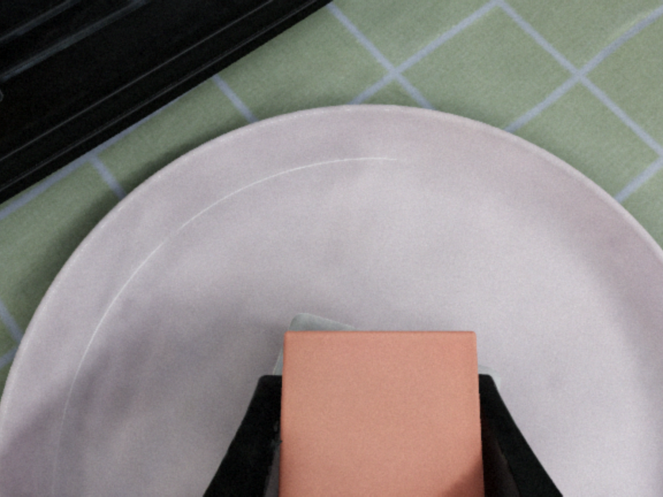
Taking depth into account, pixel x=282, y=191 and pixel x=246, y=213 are 0.013 m apart.
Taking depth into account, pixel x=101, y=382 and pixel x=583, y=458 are 0.133 m apart.
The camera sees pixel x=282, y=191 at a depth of 0.193 m.
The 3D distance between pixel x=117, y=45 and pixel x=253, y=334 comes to 0.103 m.
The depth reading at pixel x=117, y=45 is 0.203 m.
